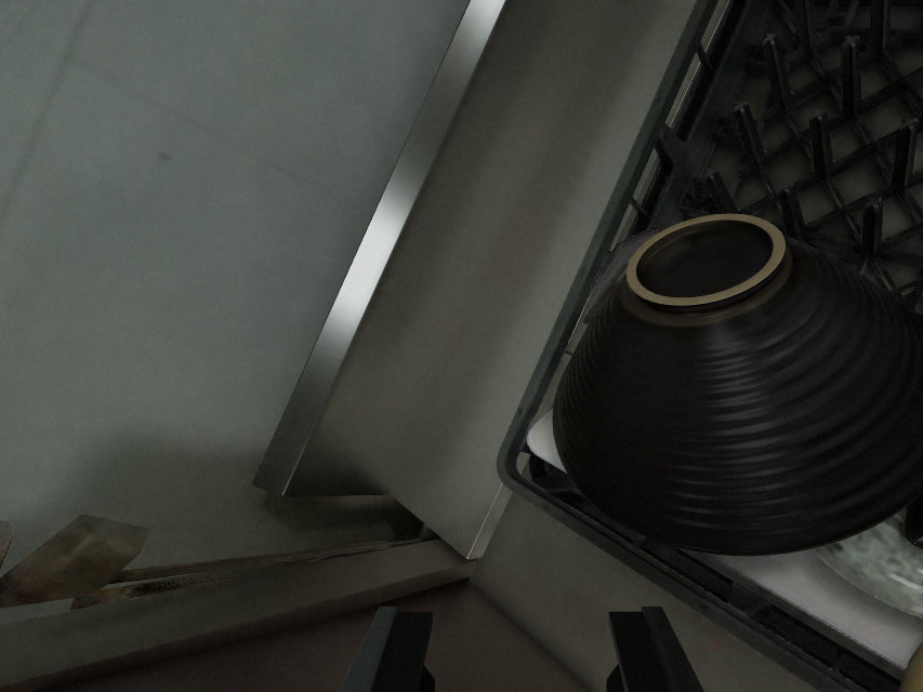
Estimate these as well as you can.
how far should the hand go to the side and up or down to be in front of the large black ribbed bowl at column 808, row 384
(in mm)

right by 138 millimeters, up by 24 millimeters

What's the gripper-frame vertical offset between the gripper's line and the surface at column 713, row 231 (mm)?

up by 97 millimeters

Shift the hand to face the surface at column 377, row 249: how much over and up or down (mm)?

left by 120 millimeters, up by 86 millimeters

